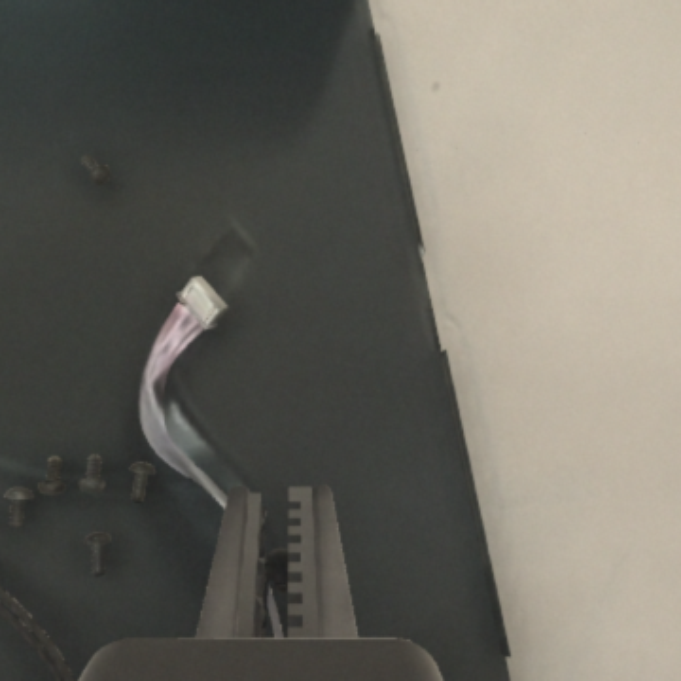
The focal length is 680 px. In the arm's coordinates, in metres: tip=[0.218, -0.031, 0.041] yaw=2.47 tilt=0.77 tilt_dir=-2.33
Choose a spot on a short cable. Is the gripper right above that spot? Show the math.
Short cable: at (152, 388)
Spot straight below the gripper: (266, 548)
Offset right in the image ≈ -0.030 m
Offset up in the image ≈ 0.040 m
Image right, in the arm's axes = (cos(yaw), sin(yaw)) = (cos(2.47), sin(2.47)) = (-0.783, 0.622)
Image up, in the arm's axes = (-sin(yaw), cos(yaw)) = (-0.622, -0.783)
Move = offset right × image right + offset up × image up = -0.030 × (-0.783, 0.622) + 0.040 × (-0.622, -0.783) = (-0.001, -0.050) m
Target = tip + move = (0.218, -0.031) + (-0.001, -0.050) = (0.217, -0.081) m
Distance to move = √((-0.001)² + (-0.050)²) = 0.050 m
Lined up (within 0.02 m)? 0.050 ≥ 0.02, so no
